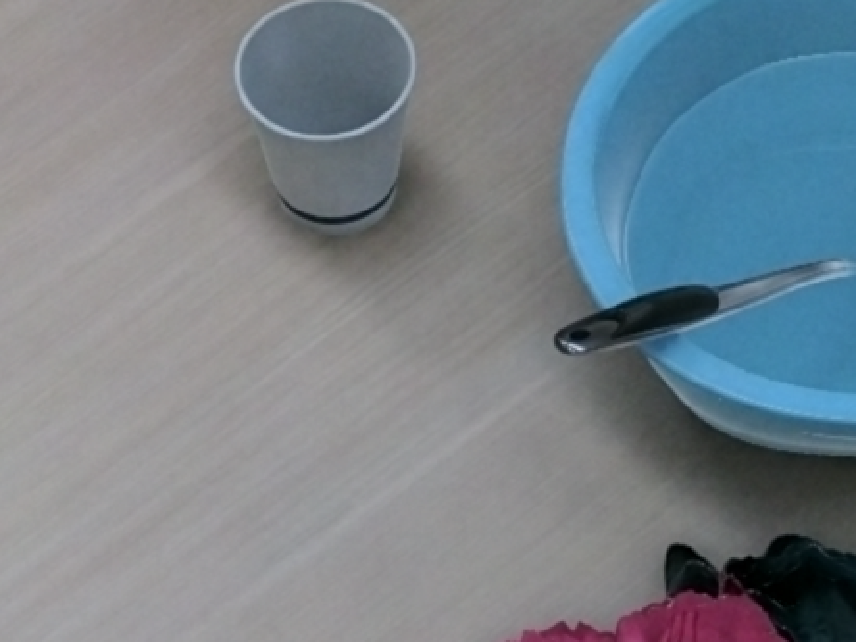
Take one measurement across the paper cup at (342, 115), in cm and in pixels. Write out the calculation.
True span ≈ 6.9 cm
Edges: (250, 115), (405, 115)
Apparent span = 405 − 250 = 155 px
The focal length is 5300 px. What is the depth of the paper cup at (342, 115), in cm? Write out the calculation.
Depth = focal length × true span / apparent span = 5300 × 6.9 / 155 = 235.9 cm
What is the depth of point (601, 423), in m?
2.311
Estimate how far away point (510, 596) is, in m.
2.267
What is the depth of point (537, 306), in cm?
234.6
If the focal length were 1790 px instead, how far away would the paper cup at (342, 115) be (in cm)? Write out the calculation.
Depth = focal length × true span / apparent span = 1790 × 6.9 / 155 = 79.7 cm
